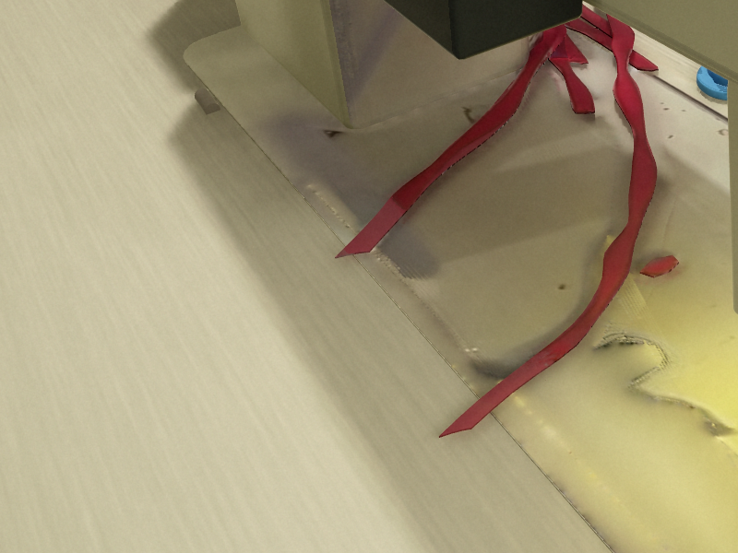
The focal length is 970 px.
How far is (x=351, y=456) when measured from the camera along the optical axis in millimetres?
312

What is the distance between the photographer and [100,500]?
1.024 feet

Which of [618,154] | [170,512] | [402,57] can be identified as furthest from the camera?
[402,57]

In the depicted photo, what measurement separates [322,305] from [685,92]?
204mm

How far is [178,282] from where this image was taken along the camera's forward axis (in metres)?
0.389

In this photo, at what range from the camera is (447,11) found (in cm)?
23.3

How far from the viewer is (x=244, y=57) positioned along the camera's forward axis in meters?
0.522

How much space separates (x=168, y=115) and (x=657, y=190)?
0.798 feet

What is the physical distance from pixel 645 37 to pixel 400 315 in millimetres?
225

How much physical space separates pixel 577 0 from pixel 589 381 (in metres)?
0.131

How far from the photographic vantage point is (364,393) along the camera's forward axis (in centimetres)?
33.1

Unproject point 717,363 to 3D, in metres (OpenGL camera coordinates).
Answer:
(0.116, -0.029, -0.319)

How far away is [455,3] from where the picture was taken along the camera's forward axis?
230mm

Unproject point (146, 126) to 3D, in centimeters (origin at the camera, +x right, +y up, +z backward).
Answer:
(-11.1, 7.5, -48.3)

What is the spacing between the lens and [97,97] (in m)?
0.512

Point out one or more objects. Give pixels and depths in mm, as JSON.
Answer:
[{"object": "long red fabric strip", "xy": [646, 159], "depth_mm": 399}]

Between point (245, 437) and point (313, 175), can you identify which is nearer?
point (245, 437)

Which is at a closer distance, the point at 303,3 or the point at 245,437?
the point at 245,437
